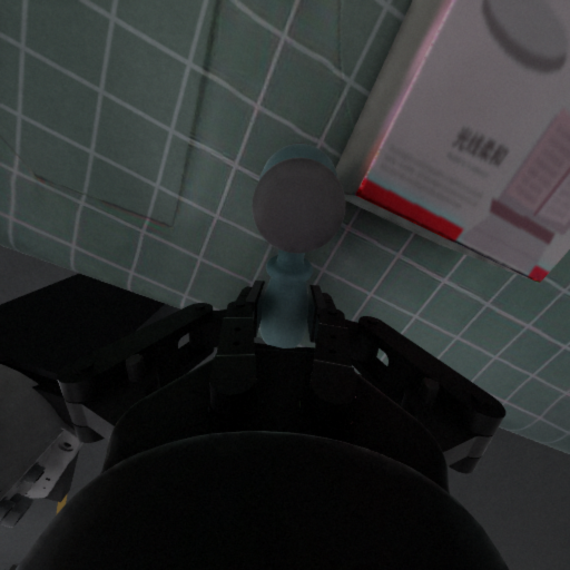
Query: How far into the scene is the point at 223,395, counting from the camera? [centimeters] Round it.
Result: 6 centimeters
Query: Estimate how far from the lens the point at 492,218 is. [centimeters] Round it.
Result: 10 centimeters
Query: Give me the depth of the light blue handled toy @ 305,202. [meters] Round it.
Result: 0.08 meters
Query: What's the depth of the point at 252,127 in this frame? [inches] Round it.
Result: 6 inches
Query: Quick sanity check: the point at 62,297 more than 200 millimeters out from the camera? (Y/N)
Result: Y
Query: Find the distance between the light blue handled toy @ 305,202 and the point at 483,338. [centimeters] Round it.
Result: 24 centimeters
